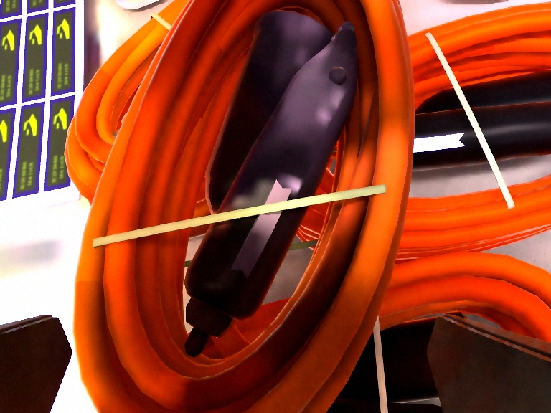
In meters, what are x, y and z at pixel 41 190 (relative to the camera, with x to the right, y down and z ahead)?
(-0.105, -0.007, 0.222)

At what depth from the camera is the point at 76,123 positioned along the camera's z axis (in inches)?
7.01

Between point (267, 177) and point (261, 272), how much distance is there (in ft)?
0.074

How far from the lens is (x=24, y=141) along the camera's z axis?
0.230m

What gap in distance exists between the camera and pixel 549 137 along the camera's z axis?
0.536ft

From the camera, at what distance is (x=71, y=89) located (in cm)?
23.4

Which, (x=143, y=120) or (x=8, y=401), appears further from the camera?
(x=143, y=120)

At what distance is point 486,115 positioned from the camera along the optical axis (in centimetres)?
16.5

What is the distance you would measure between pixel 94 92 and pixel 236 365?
119 millimetres

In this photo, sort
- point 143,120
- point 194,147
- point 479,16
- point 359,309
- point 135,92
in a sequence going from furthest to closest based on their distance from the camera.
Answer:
1. point 135,92
2. point 479,16
3. point 194,147
4. point 143,120
5. point 359,309

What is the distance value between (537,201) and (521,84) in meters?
0.051

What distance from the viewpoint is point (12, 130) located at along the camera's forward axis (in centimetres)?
23.2

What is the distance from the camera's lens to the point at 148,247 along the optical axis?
0.129 metres

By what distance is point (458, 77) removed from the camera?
0.195 meters

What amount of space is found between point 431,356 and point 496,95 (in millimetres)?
117

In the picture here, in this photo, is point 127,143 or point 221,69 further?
point 221,69

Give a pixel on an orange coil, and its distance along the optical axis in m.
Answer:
(280, 148), 0.122 m

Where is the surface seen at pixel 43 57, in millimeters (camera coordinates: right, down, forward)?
(-112, -72, 240)
